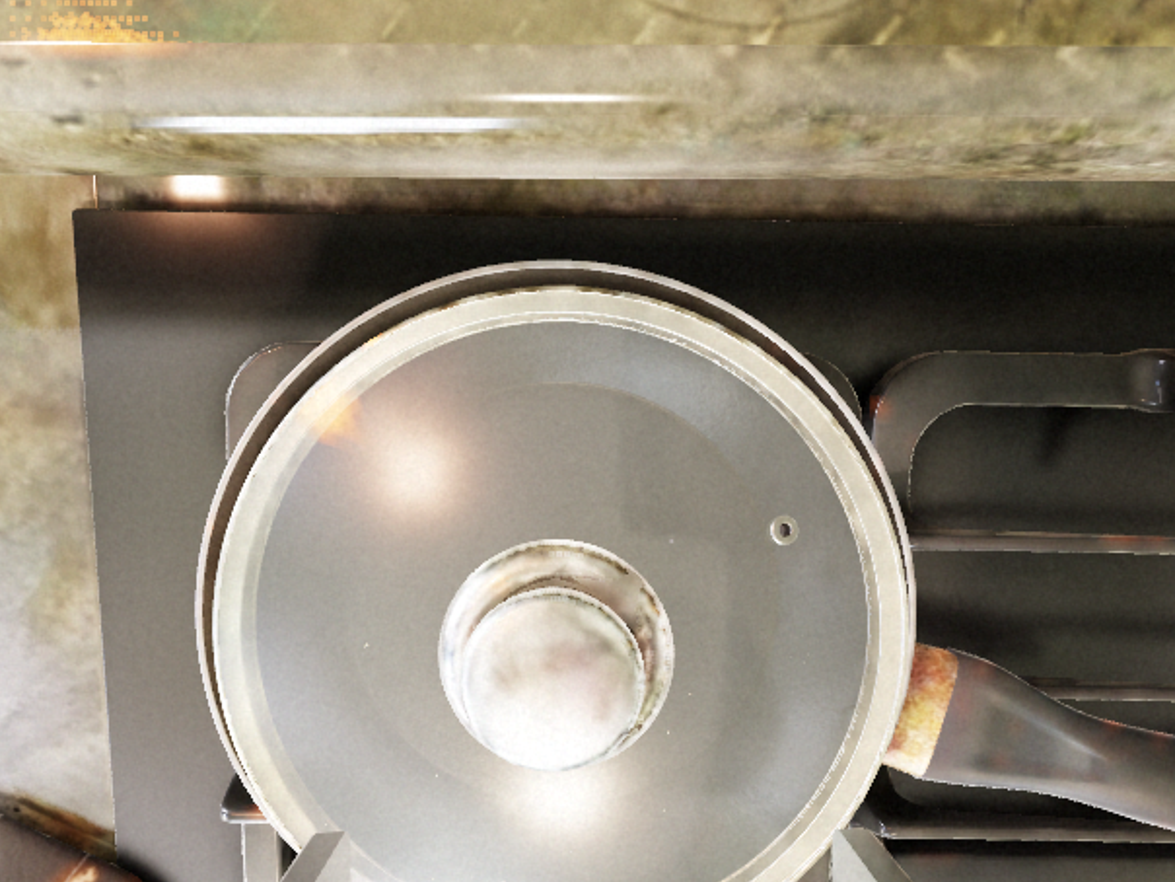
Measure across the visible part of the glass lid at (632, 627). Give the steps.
Real size ≈ 19.1 cm
Edges: (212, 627), (907, 627)
Apparent size = 907 - 212 = 695 px
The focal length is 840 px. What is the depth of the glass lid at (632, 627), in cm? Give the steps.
Distance from the camera = focal length · real size / apparent size = 840 · 19.1 / 695 = 23.1 cm
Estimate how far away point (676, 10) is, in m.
0.148
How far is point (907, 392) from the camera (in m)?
0.294
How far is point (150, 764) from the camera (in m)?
0.344
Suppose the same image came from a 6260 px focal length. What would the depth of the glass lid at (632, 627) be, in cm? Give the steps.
Distance from the camera = focal length · real size / apparent size = 6260 · 19.1 / 695 = 172.0 cm
